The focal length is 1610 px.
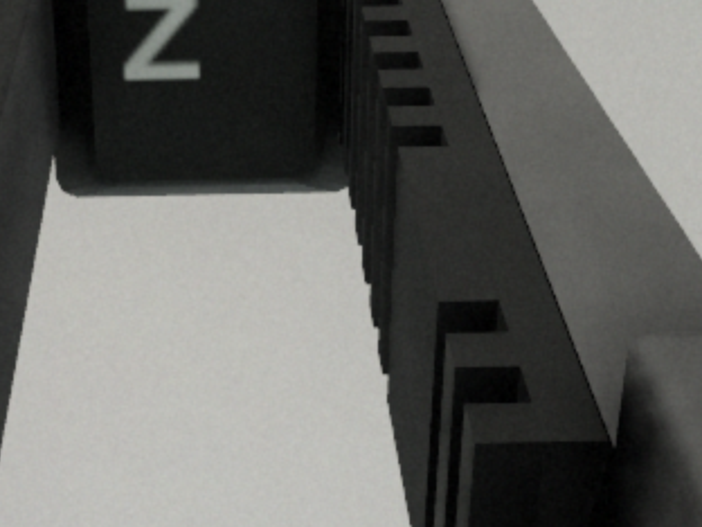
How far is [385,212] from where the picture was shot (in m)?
0.069

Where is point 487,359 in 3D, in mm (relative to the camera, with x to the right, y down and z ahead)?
(4, 3, 50)

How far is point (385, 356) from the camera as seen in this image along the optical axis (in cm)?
7.1

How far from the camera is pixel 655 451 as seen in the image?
0.138ft

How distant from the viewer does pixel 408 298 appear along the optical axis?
6.2 cm

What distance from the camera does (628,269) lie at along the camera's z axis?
5.5cm

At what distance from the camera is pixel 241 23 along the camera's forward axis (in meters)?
0.087

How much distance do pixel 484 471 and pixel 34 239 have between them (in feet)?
0.124

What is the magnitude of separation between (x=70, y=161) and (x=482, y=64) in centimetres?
3.1

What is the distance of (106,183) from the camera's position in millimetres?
90

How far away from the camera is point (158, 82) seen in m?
0.088

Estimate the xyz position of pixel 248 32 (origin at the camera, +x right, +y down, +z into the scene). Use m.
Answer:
(-0.006, -0.012, 0.087)

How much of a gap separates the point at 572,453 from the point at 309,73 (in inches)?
1.77

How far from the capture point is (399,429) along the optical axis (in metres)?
0.065

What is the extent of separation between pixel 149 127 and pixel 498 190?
0.033 meters

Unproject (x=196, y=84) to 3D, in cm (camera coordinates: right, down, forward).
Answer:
(-0.8, -1.0, 8.8)
